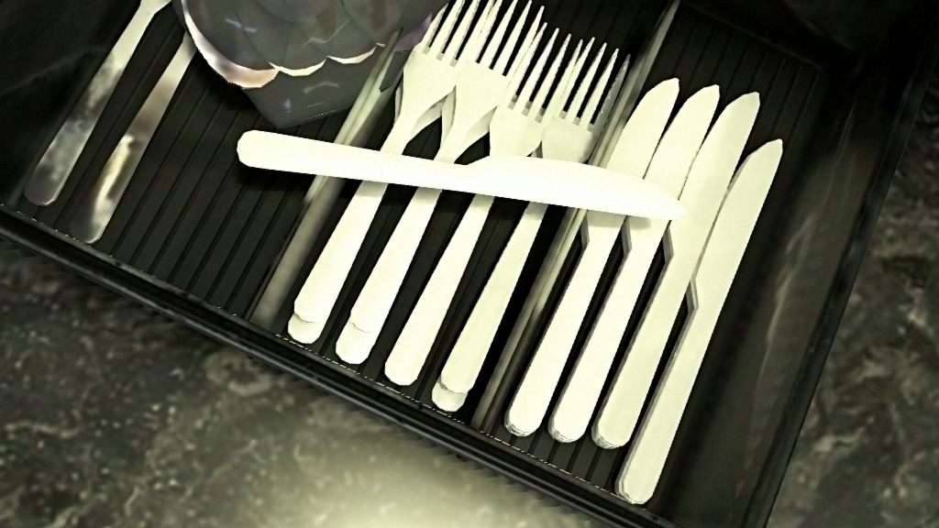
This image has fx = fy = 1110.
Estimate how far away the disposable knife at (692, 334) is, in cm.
44.7
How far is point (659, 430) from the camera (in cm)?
41.6
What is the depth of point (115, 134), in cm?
43.5
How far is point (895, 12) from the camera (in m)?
0.43
